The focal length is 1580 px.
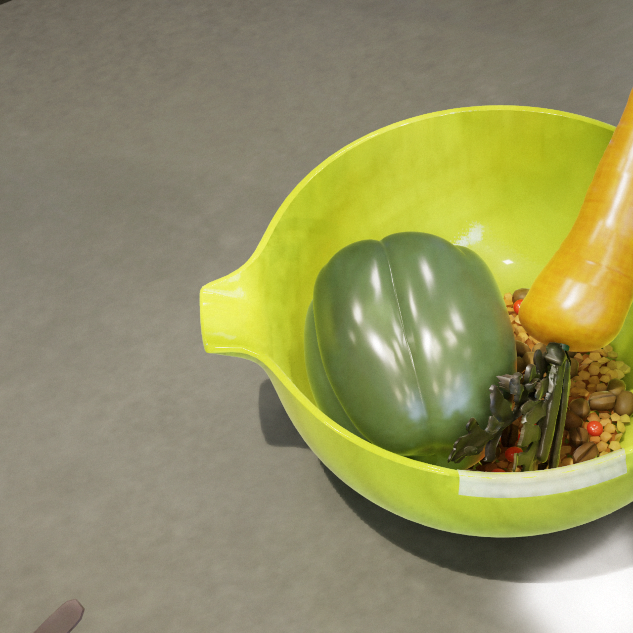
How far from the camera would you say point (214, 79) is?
0.812 metres

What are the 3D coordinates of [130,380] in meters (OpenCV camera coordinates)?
(-0.081, 0.028, 0.690)

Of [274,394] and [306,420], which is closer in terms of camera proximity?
[306,420]

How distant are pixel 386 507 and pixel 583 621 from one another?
91mm

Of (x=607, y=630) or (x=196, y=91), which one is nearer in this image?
(x=607, y=630)

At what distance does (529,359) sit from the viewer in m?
0.653

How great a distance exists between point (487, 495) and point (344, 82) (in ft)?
1.054

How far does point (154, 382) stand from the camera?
2.258 feet

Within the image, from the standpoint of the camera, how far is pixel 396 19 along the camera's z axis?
0.832 metres

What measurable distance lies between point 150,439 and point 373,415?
0.127 meters

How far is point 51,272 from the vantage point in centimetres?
73.4

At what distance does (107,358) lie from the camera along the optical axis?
699 mm

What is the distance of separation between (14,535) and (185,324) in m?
0.125

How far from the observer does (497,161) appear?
0.669 metres

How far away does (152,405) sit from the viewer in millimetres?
680

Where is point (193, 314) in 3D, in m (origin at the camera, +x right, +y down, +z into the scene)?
(-0.055, -0.001, 0.711)

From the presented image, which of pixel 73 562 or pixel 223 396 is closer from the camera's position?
pixel 73 562

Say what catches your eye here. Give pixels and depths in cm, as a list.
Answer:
- orange vegetable [577, 318]: 59.4 cm
